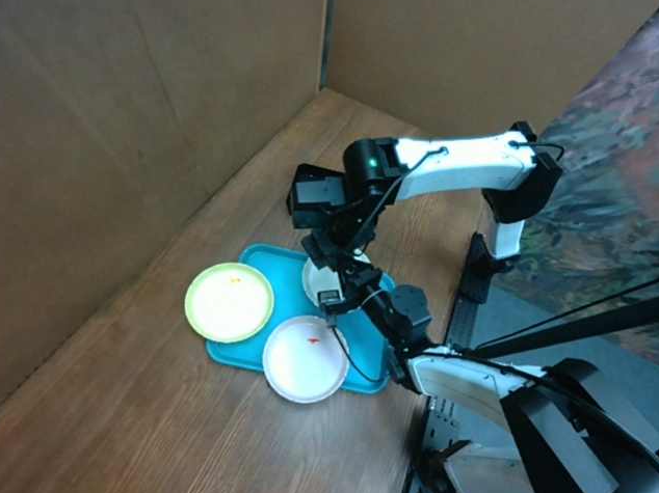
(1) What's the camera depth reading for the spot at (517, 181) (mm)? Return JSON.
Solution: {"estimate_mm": 357}
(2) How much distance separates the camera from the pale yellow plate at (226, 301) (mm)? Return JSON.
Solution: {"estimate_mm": 606}
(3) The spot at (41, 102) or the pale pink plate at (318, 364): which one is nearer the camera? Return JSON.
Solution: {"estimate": "spot at (41, 102)"}
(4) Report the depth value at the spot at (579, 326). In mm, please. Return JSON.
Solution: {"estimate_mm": 348}
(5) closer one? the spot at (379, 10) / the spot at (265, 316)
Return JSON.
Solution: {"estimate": "spot at (265, 316)"}
